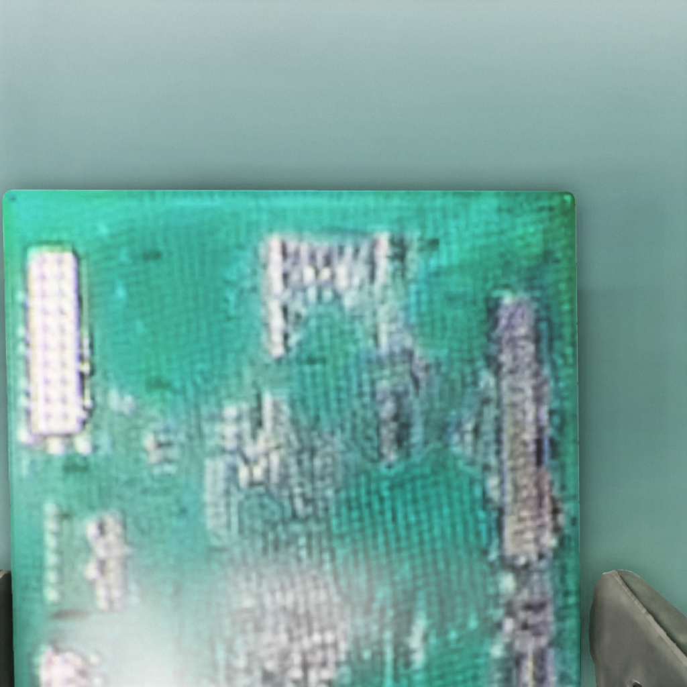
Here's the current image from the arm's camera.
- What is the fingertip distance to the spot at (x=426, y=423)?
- 0.034 m from the fingertips.
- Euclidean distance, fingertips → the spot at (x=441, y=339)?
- Distance is 0.046 m.
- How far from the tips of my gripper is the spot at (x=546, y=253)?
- About 0.066 m from the spot at (x=546, y=253).
